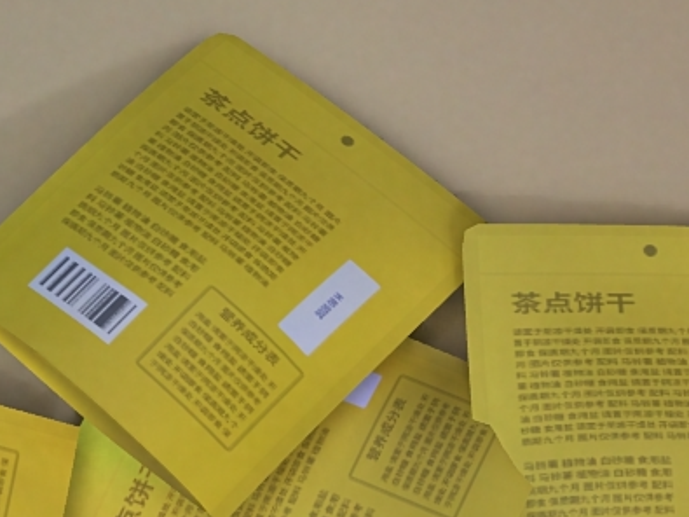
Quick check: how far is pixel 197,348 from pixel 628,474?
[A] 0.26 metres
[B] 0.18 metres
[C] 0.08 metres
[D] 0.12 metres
B
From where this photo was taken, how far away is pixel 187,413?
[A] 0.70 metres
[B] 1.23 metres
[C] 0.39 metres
B
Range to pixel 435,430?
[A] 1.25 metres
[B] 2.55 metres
A
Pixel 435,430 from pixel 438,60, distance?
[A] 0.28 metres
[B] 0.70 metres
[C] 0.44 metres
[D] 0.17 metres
D
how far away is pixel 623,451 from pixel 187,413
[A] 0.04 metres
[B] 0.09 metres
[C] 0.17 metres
C
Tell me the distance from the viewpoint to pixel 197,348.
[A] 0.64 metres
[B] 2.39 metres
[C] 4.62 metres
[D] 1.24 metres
D
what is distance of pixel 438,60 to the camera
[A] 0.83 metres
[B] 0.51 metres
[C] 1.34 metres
C
